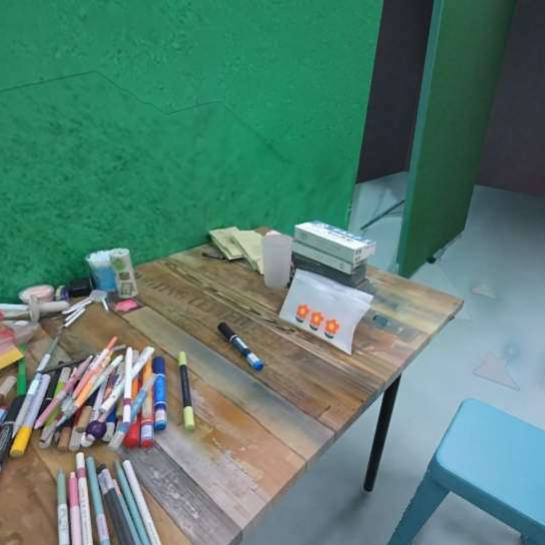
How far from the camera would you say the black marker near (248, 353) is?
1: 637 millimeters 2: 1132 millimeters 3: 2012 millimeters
1: 637 millimeters
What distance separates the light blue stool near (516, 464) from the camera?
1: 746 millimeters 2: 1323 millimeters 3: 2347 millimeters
1: 746 millimeters
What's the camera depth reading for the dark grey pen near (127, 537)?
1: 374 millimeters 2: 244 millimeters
1: 374 millimeters
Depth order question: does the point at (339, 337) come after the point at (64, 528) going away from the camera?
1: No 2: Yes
2: Yes
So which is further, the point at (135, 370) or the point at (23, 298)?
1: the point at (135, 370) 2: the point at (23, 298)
2: the point at (23, 298)
